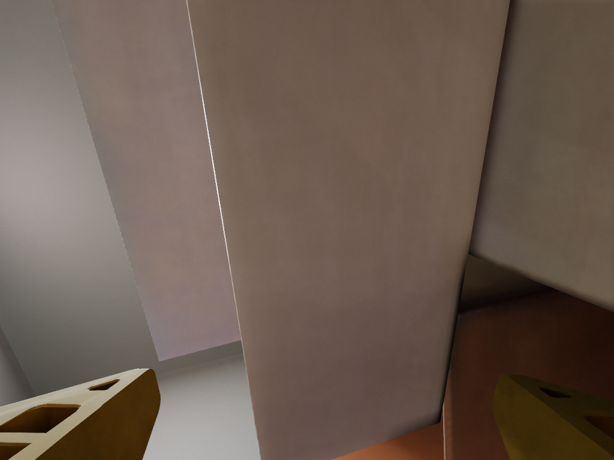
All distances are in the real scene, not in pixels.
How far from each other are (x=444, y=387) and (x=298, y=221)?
0.066 m

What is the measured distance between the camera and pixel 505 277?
26.1 cm

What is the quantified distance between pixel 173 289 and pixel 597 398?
7.21 inches

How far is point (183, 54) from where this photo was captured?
146mm

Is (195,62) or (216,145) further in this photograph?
(195,62)

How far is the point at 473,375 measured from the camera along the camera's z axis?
0.220 meters

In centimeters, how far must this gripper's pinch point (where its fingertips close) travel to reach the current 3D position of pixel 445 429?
18.9

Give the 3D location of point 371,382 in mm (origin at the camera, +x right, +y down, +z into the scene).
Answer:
(16, 37, 77)

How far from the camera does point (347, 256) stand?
61 millimetres

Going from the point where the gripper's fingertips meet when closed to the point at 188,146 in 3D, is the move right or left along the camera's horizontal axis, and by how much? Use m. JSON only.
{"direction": "left", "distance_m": 0.065}

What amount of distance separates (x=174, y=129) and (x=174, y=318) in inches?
4.36

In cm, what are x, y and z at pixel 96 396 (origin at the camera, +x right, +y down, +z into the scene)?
(-4.8, 3.8, 7.2)

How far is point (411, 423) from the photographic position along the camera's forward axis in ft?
0.287

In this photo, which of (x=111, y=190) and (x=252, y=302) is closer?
(x=252, y=302)

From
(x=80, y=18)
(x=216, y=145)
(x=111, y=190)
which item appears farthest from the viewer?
(x=111, y=190)

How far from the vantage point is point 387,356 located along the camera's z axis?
0.245 ft

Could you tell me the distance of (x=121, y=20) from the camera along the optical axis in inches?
5.30

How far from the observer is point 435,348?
0.079m

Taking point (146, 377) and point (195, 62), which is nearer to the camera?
point (146, 377)

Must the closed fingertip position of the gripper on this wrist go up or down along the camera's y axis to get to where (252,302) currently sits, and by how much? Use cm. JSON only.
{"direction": "up", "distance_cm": 3.0}

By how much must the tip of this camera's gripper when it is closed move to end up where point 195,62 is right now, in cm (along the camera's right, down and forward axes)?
(-5.7, -12.3, 5.9)

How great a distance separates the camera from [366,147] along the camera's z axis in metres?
0.054

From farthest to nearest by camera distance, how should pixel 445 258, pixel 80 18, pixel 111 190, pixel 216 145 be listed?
pixel 111 190 > pixel 80 18 > pixel 445 258 > pixel 216 145

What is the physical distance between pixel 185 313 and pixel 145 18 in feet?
0.505

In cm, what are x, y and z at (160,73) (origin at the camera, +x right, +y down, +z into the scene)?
(-6.8, -7.2, 14.6)

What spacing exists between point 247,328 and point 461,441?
244mm
